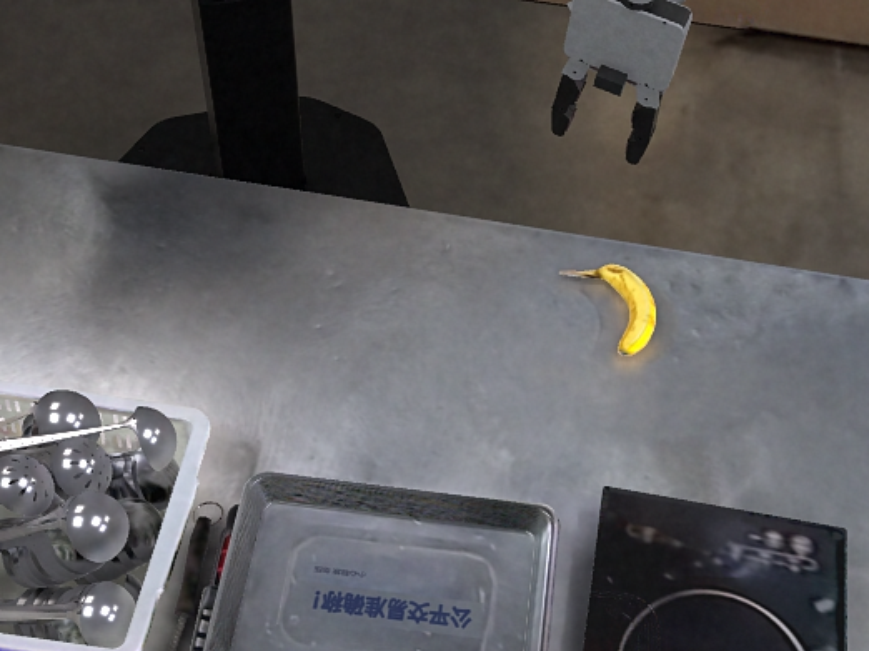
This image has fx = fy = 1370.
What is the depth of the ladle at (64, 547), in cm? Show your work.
Real size ≈ 5.9 cm
Opposite edges: (48, 536), (95, 570)
Size in the image = √((95 − 48)² + (570 − 536)²) = 58 px
Depth = focal length × real size ÷ size in the image = 1370 × 5.9 ÷ 58 = 139.4 cm
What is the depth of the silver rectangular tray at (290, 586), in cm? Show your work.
Real size ≈ 33.8 cm
Opposite edges: (223, 572), (552, 612)
Size in the image = √((552 − 223)² + (612 − 572)²) = 331 px
Depth = focal length × real size ÷ size in the image = 1370 × 33.8 ÷ 331 = 139.9 cm
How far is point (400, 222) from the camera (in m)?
1.883
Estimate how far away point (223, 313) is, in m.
1.768
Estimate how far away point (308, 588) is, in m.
1.417
